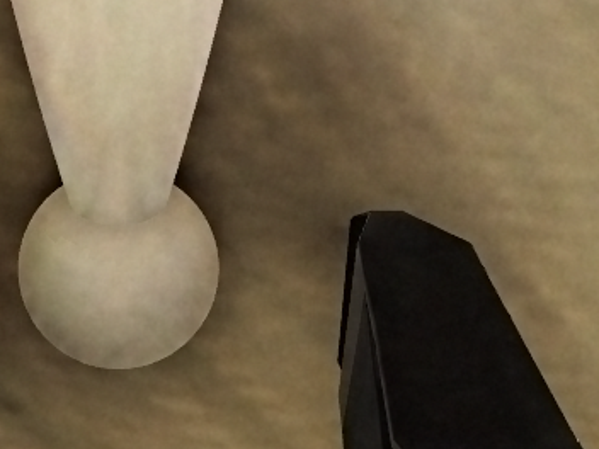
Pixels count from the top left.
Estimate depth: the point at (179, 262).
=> It's about 13.4 cm away.
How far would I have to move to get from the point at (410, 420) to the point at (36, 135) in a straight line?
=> roughly 5.5 cm
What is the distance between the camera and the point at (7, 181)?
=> Estimated at 14.7 cm.
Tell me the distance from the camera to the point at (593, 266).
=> Roughly 16.0 cm.
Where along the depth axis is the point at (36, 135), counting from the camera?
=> Roughly 14.4 cm.
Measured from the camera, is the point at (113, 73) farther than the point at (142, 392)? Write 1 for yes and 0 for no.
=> 0
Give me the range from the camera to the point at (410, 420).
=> Around 11.3 cm.
